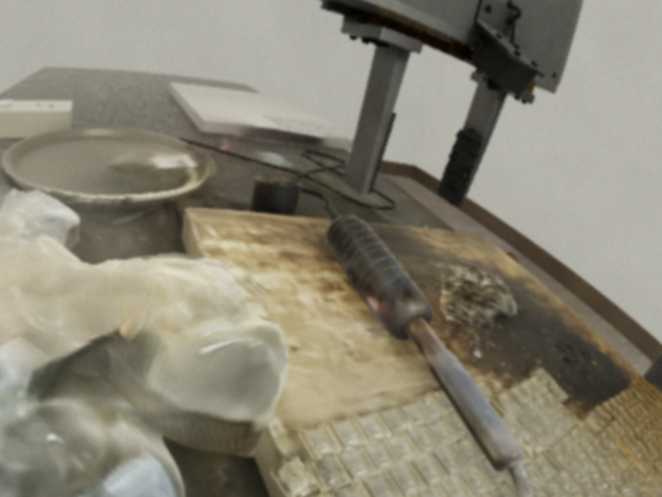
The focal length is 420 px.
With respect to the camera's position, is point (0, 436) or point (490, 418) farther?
point (490, 418)

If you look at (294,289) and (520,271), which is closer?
(294,289)

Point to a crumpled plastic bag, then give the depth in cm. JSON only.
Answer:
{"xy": [204, 366], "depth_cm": 14.7}

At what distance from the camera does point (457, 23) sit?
7.21 inches

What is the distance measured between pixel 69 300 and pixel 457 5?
0.780 ft

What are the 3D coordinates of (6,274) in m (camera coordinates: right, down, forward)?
(-0.165, 0.012, 0.168)

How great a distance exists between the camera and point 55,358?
153mm

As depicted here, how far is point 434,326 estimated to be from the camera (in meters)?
0.29

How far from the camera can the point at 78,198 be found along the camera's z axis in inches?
13.09

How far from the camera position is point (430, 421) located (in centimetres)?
19.6

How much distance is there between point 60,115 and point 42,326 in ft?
1.55

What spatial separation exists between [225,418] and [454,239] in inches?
14.55

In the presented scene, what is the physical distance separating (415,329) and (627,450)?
0.18 metres

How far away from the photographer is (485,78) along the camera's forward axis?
193 mm

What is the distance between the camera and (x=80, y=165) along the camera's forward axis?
0.42 meters

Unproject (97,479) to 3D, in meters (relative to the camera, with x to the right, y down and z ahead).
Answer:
(-0.079, 0.080, 0.112)

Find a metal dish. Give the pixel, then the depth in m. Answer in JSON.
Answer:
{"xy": [164, 176], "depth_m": 0.454}

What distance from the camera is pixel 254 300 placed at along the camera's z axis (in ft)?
0.82

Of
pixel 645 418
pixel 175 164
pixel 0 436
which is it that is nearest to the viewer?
pixel 0 436

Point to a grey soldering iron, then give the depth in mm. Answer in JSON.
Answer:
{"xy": [390, 305], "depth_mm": 250}
